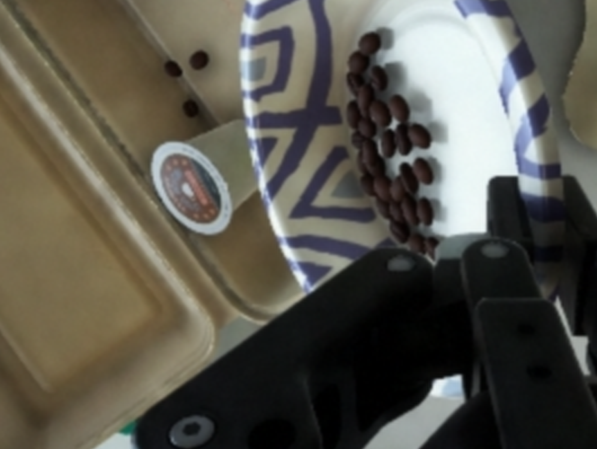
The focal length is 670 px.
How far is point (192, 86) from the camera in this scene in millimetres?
369

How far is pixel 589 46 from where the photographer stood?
265 millimetres

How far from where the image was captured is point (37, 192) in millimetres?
394

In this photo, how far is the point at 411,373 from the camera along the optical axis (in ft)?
0.391

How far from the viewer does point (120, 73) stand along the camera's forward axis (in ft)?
1.194

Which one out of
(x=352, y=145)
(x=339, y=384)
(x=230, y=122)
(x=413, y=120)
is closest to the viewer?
(x=339, y=384)

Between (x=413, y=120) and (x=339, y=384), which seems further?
(x=413, y=120)

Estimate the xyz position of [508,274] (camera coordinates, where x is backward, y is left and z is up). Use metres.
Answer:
(-0.111, -0.036, -0.008)

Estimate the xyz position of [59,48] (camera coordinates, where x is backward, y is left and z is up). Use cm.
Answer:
(-35.5, 12.0, 9.2)

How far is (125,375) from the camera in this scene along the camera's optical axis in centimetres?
40.6

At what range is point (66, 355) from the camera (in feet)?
1.344

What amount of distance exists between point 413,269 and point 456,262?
0.58 inches

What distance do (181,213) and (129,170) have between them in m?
0.036

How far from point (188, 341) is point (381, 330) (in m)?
0.288

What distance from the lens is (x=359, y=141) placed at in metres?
0.248

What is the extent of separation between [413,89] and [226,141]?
0.449 feet

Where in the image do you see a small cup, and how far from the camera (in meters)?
(210, 170), 0.319 meters
